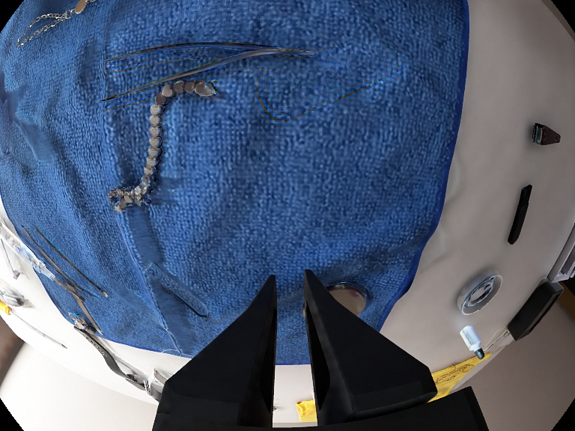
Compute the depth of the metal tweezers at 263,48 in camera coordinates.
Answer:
70 millimeters.
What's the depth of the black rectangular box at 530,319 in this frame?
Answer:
170 millimeters.
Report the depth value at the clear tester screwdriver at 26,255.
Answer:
109 millimeters.
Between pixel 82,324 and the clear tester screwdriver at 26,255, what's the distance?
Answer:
95 millimeters.
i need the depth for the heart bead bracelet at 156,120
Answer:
83 millimeters.
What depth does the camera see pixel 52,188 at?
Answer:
93 millimeters.
